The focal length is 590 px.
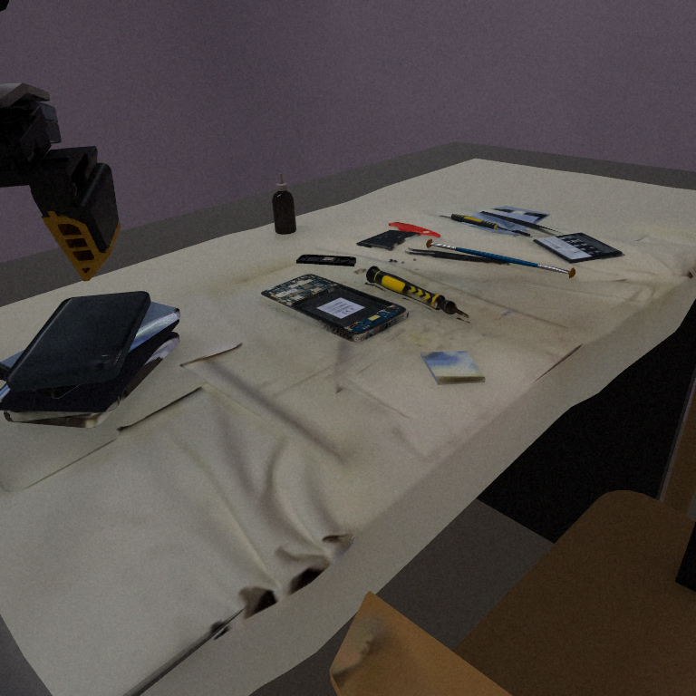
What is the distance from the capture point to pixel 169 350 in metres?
0.49

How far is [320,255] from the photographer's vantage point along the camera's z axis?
0.68 metres

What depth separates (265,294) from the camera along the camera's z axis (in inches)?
22.67

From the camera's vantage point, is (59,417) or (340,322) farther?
(340,322)

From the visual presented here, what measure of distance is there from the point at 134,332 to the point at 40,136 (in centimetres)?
16.3

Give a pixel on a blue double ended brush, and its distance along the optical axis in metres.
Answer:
(474, 252), 0.655 metres

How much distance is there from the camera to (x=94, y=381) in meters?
0.39

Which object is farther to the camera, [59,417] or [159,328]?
[159,328]

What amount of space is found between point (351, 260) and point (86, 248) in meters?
0.36

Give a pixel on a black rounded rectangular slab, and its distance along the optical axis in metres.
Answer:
(91, 343), 0.422 metres

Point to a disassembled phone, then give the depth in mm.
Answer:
(318, 301), 565 mm

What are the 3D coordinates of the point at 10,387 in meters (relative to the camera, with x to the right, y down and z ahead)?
(-0.222, 0.026, 0.387)

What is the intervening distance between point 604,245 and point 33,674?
0.69m

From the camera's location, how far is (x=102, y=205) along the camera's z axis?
344 millimetres

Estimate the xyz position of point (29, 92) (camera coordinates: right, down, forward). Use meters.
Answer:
(-0.195, -0.156, 0.361)

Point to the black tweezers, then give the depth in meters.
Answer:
(434, 255), 0.663 meters

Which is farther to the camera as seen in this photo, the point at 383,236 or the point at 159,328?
the point at 383,236

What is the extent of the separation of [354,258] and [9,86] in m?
0.38

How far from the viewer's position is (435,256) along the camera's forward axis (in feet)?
2.17

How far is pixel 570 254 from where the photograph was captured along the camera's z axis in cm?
64.6

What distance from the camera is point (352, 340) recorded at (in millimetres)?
500
